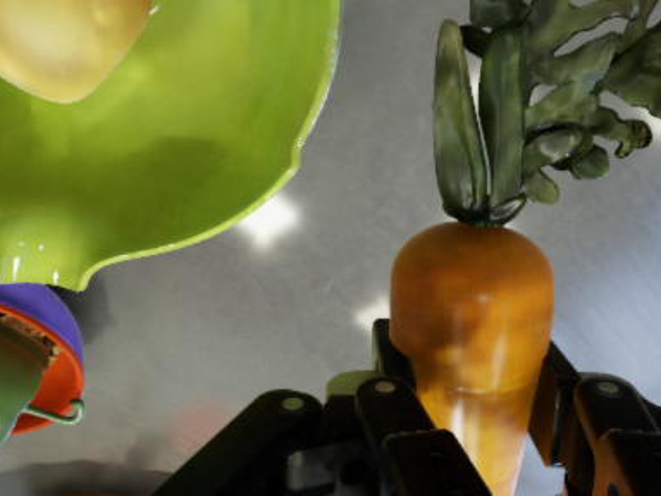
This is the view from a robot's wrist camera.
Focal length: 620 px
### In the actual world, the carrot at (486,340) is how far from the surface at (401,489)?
4.9 cm

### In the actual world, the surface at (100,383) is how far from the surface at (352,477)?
37.4 cm

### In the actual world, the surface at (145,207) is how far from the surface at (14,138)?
6.2 cm

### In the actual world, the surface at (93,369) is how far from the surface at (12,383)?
11.1 cm

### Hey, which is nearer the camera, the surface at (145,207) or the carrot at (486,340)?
the carrot at (486,340)

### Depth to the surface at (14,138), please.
25.8 cm

